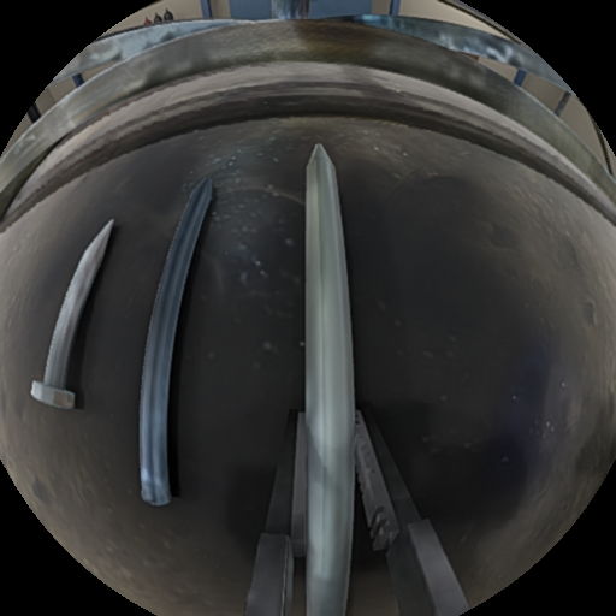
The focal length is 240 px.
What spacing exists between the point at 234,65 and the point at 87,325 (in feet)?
0.87

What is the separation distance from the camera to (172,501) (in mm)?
83

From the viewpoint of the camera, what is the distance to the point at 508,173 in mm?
194

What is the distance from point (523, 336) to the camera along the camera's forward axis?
0.12 m

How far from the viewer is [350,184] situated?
6.37 inches

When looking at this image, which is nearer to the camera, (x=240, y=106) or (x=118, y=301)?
(x=118, y=301)

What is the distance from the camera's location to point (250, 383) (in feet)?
0.36

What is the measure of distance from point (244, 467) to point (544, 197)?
44.3 centimetres

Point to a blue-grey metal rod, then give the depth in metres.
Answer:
(154,396), 0.092 metres

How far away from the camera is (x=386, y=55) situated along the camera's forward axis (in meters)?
0.12

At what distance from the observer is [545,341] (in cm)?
11.4

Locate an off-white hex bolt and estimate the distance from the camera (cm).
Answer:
(66, 333), 10.0 cm

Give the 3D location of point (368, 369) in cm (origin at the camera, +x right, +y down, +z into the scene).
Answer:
(3.0, 3.1, 11.2)

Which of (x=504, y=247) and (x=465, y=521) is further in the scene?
(x=504, y=247)

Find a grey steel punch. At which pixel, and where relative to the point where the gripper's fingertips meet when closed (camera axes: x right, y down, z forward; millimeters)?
(325,560), offset (-2, 47, -36)

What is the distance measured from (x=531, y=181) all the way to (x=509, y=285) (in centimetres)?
25.5

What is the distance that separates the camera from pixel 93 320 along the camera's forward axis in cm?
12.1

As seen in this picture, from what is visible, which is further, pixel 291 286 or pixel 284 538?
pixel 291 286

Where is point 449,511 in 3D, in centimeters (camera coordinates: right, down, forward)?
(7.9, 11.3, 7.9)

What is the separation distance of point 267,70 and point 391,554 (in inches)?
27.51
